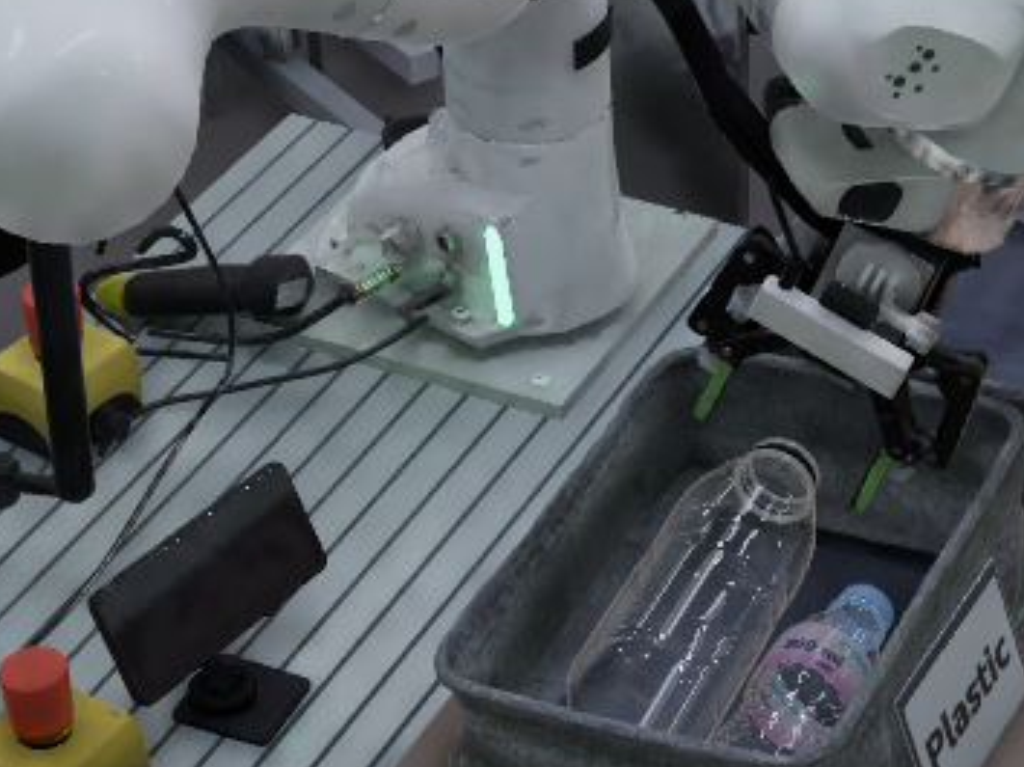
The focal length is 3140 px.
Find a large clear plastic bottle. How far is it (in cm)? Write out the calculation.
Location: (704, 606)
Opposite edges: (645, 554), (772, 627)
Apparent span = √((772 - 645)² + (627 - 554)²) = 146 px
Real span ≈ 7.5 cm
Depth = focal length × real span / apparent span = 3140 × 7.5 / 146 = 161.3 cm
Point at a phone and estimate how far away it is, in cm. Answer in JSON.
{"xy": [267, 528], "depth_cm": 183.2}
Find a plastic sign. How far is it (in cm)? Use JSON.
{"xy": [938, 707], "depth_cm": 155.6}
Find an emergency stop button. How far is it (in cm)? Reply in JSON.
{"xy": [94, 751], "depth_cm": 172.3}
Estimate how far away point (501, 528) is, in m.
1.98
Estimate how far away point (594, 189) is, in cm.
209.5
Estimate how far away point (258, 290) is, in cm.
211.8
